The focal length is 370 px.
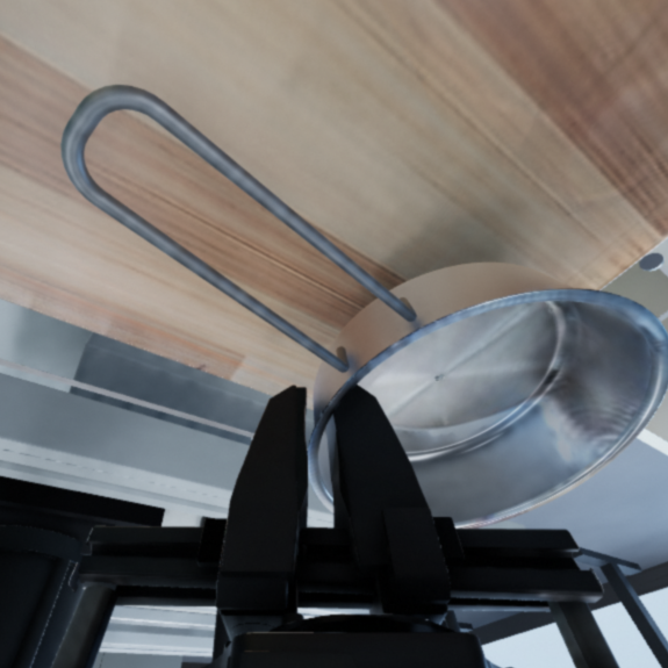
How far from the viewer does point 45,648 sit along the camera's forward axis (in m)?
0.177

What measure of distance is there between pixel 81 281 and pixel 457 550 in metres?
0.132

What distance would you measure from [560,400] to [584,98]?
91 millimetres

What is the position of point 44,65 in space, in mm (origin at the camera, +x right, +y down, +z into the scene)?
(-69, -64, 82)

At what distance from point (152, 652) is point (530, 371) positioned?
61.0 centimetres

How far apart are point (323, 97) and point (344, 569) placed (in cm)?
11.0

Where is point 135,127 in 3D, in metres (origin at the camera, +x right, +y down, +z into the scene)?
(-0.053, -0.054, 0.093)

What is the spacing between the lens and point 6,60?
3.16 inches

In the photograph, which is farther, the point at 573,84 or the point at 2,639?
the point at 2,639

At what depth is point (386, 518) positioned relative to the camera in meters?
0.072

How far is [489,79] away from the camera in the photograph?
10.0 cm

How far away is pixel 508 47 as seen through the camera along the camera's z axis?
9.6 cm

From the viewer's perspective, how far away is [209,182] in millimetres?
104

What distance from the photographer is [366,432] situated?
0.089 metres

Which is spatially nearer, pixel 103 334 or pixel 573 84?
pixel 573 84

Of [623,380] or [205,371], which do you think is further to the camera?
[205,371]

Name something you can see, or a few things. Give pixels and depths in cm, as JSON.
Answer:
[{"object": "silver metal pot", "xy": [496, 445], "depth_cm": 14.7}]

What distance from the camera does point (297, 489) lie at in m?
0.074
